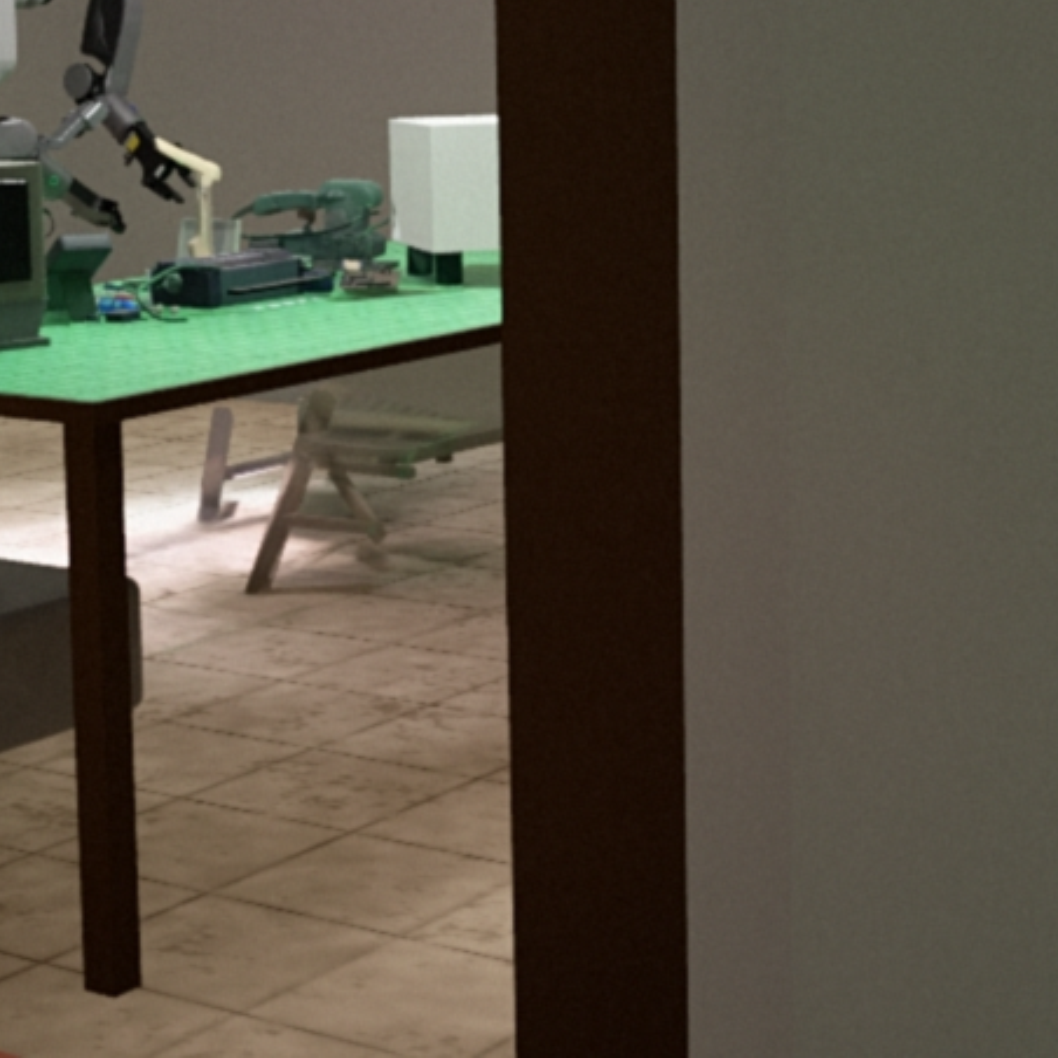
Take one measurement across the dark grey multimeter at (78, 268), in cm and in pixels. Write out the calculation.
Physical size ≈ 12.7 cm
Edge pixels: (78, 234), (78, 322)
Size in pixels = 322 − 234 = 88 px
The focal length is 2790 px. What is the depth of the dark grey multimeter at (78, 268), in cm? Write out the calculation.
Distance from the camera = focal length × physical size ÷ size in pixels = 2790 × 12.7 ÷ 88 = 402.6 cm
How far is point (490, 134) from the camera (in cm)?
420.3
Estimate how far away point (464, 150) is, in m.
4.20
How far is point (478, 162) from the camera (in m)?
4.20
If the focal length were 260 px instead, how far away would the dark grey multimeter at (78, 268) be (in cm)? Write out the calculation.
Distance from the camera = focal length × physical size ÷ size in pixels = 260 × 12.7 ÷ 88 = 37.5 cm
